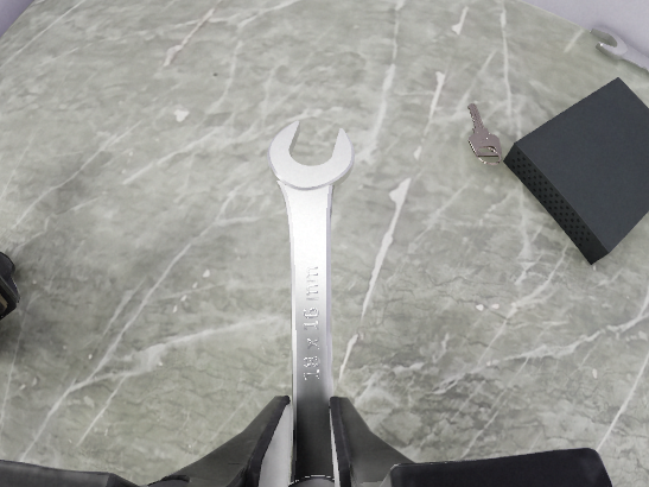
1. If I drew a straight line from the black flat box at (619, 169) to the silver wrench at (307, 361), how long would it be? Use a full sentence.
The actual distance between the black flat box at (619, 169) and the silver wrench at (307, 361) is close to 10.9 in.
2. If I drew a straight line from the spot at (239, 462) to the spot at (392, 111), how long would it be? Use a full sentence.
The actual distance between the spot at (239, 462) and the spot at (392, 111) is close to 11.3 in.
3. If I drew a straight line from the spot at (293, 274) to the spot at (156, 462), how long would it be? Use a full sentence.
The actual distance between the spot at (293, 274) and the spot at (156, 462) is close to 6.4 in.
4. If I drew a straight line from the spot at (180, 231) to the spot at (128, 402), how long would it be? Use a full sentence.
The actual distance between the spot at (180, 231) and the spot at (128, 402) is close to 4.6 in.
5. The black flat box at (619, 169) is further than the silver wrench at (307, 361) by how much? Use a full sentence.
How much farther the black flat box at (619, 169) is than the silver wrench at (307, 361) from the camera: 5.0 in.
6. What's the distance from my viewpoint to the spot at (156, 462)? Use a full sentence.
Relative to the camera, the spot at (156, 462) sits at a depth of 8.9 in.
